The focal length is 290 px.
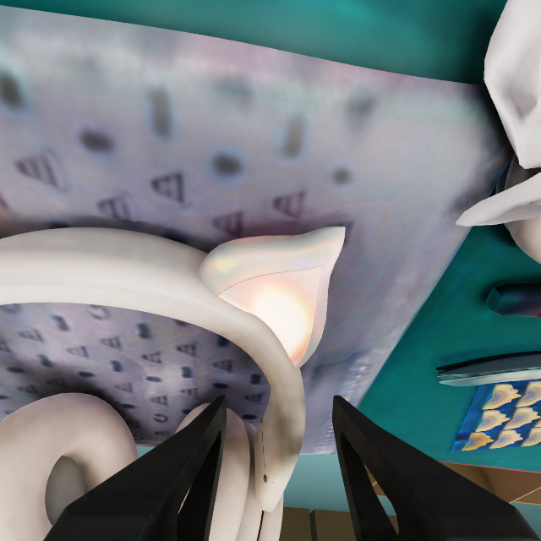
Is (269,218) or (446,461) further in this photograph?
(446,461)

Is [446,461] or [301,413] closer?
[301,413]

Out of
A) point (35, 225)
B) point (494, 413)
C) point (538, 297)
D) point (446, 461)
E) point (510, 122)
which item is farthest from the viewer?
point (446, 461)

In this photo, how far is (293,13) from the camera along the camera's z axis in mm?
87

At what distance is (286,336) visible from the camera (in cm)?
10.0

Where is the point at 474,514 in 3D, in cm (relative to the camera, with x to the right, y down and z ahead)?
(4.0, 4.8, 5.6)

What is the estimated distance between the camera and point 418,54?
0.305 feet

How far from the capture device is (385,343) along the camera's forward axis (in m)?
0.15

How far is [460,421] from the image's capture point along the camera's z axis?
0.738 ft

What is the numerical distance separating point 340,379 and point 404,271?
7.9cm

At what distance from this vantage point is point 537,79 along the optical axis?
0.08 metres

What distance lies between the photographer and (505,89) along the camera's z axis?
0.08 m

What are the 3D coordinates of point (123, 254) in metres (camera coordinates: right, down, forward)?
(-0.044, -0.005, 0.086)

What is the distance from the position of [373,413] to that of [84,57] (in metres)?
0.25

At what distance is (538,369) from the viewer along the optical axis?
0.601 feet

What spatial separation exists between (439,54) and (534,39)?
26mm

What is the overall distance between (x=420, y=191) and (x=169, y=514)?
0.392ft
